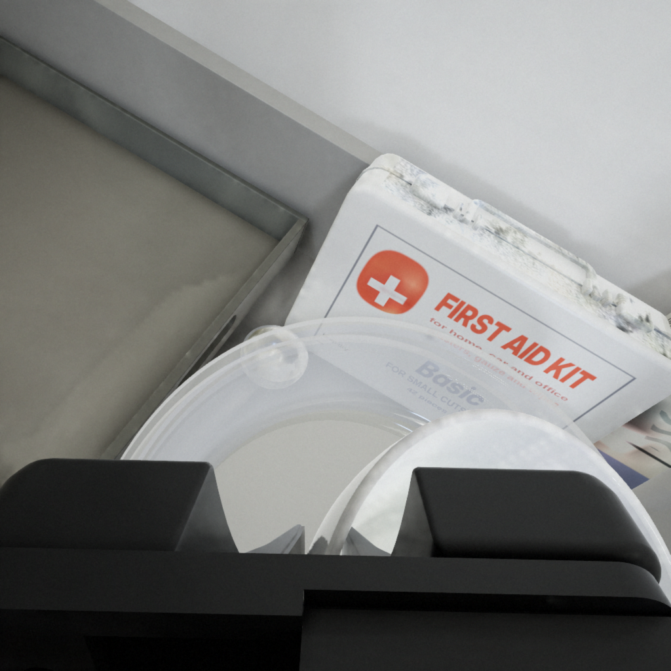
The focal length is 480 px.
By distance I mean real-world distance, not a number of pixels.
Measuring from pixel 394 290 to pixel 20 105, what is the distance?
1.043 ft

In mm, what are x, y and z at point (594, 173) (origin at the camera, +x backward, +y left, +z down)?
(-276, -148, -92)

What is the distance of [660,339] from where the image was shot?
0.257 m

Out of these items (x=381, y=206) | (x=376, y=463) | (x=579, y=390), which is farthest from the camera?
(x=579, y=390)

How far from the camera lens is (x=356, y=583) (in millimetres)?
36

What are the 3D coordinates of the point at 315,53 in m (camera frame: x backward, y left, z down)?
(-0.291, 0.012, -0.169)

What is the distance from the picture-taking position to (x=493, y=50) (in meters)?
0.254

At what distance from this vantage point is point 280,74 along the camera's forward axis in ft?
1.013

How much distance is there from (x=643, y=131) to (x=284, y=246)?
216 millimetres

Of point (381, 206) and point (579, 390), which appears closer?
point (381, 206)

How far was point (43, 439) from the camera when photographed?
24.7 centimetres

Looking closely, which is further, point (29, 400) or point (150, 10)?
point (150, 10)

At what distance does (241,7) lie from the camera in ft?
0.950

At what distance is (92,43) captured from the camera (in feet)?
1.068

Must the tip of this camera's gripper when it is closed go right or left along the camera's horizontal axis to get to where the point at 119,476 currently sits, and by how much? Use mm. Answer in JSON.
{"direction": "left", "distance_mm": 16}

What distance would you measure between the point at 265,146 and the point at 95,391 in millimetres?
190

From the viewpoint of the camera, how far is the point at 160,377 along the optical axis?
28.5cm

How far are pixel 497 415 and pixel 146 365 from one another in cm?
21.0

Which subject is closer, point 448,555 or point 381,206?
point 448,555

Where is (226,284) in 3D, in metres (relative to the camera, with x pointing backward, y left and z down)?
(-0.337, 0.076, -0.036)

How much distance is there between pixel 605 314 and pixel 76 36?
375 millimetres

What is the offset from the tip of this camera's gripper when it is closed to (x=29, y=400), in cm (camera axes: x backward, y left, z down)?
(-10.1, 15.6, -2.9)

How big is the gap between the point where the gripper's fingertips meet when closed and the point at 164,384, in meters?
0.135

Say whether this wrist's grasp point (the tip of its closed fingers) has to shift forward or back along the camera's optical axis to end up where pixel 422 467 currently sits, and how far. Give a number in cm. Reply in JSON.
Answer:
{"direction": "back", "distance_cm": 10.4}

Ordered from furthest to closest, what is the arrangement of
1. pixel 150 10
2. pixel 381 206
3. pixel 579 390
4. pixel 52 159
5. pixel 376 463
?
pixel 52 159 → pixel 150 10 → pixel 579 390 → pixel 381 206 → pixel 376 463

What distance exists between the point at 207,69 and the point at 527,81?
0.629 feet

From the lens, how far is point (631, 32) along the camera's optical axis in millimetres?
227
